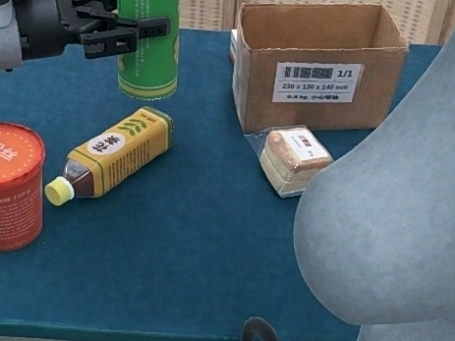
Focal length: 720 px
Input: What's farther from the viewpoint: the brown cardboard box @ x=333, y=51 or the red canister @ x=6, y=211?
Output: The brown cardboard box
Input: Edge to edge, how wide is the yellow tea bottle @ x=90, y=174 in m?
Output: Around 0.067 meters
